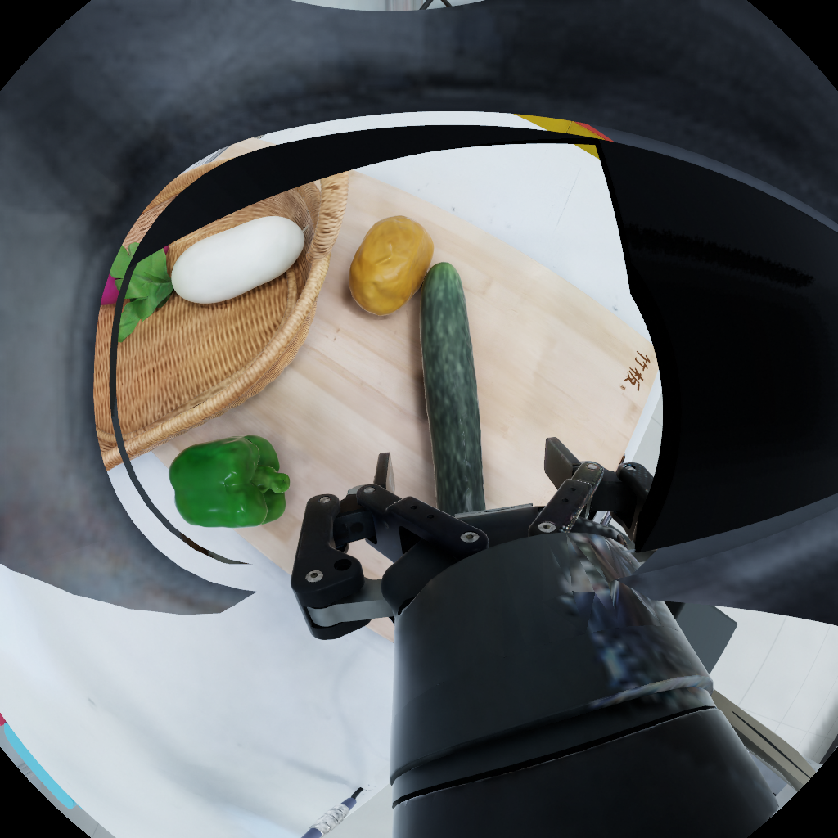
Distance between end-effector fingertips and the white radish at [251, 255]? 9.0 in.
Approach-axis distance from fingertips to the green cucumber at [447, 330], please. 2.6 in.
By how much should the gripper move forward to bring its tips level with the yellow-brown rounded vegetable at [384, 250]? 3.0 in.
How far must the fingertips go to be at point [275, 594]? 8.3 in.
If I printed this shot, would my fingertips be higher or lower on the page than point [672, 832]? Higher.
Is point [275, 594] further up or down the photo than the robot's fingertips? Down.
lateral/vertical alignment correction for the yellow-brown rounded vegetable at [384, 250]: Left 2.1 in, up 4.8 in.
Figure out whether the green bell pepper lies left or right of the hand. Left.
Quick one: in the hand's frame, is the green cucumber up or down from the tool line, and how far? Up 2.5 in.
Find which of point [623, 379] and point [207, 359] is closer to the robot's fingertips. Point [623, 379].
